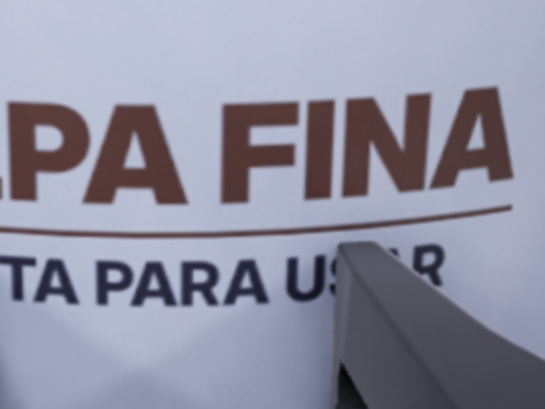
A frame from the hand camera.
The spot at (346, 112) sits 11.4 cm from the camera.
The spot at (150, 44) sits 11.0 cm from the camera.
The distance of the spot at (248, 110) from the spot at (346, 112) is about 0.9 cm.
